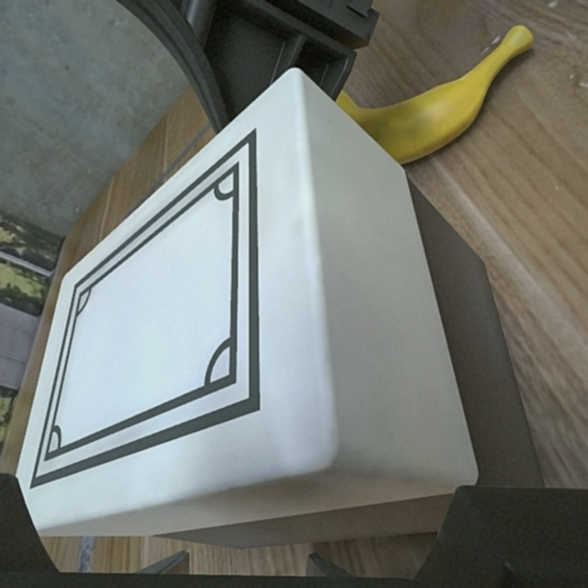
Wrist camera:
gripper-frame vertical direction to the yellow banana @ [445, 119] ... Up.
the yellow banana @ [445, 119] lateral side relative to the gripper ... Right.
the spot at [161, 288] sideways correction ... Left 2.8 cm.
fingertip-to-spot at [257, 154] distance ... 12.4 cm.
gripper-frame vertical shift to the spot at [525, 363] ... Up 3.7 cm.
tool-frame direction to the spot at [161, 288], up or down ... Up.
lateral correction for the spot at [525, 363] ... Right.
